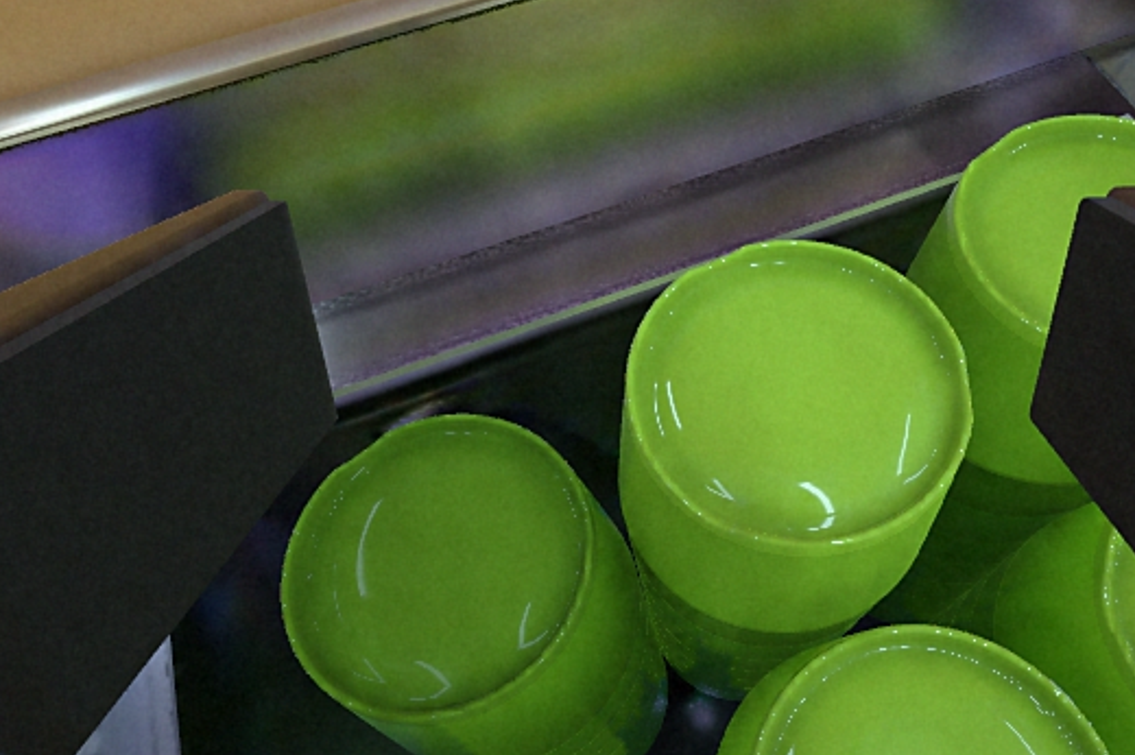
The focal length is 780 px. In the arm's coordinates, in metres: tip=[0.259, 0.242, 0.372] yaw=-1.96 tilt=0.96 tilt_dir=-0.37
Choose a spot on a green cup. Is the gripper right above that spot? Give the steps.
Green cup: pixel (782, 492)
Going straight down, the gripper lands at: (698, 701)
Gap right in the picture ≈ 0.023 m
Gap up in the picture ≈ 0.018 m
Picture right, in the arm's axes = (cos(yaw), sin(yaw)) = (cos(-1.96), sin(-1.96)) = (-0.379, -0.925)
Picture up, in the arm's axes = (-sin(yaw), cos(yaw)) = (0.925, -0.379)
Move = gap right × picture right + gap up × picture up = 0.023 × (-0.379, -0.925) + 0.018 × (0.925, -0.379) = (0.008, -0.028) m
New position = tip + move = (0.259, 0.242) + (0.008, -0.028) = (0.267, 0.214) m
Distance to move = √(0.008² + (-0.028)²) = 0.029 m
Lined up (within 0.02 m)? 0.029 ≥ 0.02, so no
